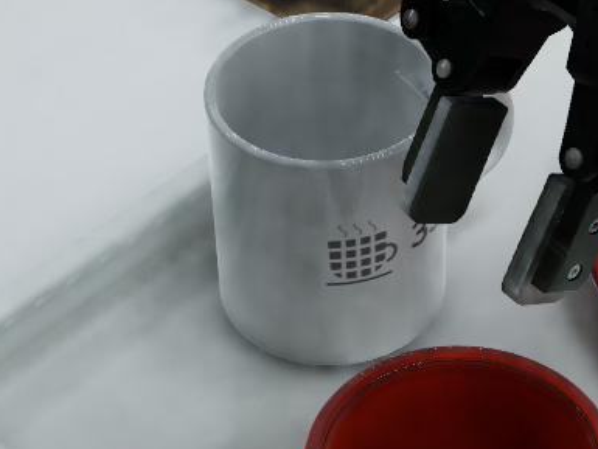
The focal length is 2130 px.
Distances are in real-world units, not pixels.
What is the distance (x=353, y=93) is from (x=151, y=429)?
14.0 cm

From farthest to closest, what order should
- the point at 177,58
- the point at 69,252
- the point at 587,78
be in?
1. the point at 177,58
2. the point at 69,252
3. the point at 587,78

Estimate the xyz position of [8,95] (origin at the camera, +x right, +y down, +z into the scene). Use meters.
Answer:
(-0.119, -0.053, 0.873)

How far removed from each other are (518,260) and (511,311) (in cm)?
20.4

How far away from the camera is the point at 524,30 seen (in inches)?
22.70

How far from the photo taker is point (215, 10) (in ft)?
2.992

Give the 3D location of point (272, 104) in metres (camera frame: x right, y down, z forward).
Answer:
(-0.009, -0.043, 0.761)

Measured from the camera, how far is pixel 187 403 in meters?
0.741

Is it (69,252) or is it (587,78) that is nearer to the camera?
(587,78)

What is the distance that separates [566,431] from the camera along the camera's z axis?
638 mm

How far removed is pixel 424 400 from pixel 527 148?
0.671 feet

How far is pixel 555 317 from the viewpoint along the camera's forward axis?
0.765 metres

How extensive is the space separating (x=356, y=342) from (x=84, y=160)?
0.160m

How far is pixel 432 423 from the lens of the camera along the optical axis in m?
0.662

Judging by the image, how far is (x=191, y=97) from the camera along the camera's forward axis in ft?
2.852

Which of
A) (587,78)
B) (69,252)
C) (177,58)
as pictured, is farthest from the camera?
(177,58)

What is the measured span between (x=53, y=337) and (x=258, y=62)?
0.122m

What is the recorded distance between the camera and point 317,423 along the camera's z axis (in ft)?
2.048

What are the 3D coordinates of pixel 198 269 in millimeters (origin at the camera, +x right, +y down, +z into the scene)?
(-37, 17, 789)

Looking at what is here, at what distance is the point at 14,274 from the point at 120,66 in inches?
4.97

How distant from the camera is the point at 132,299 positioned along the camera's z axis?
0.777 meters
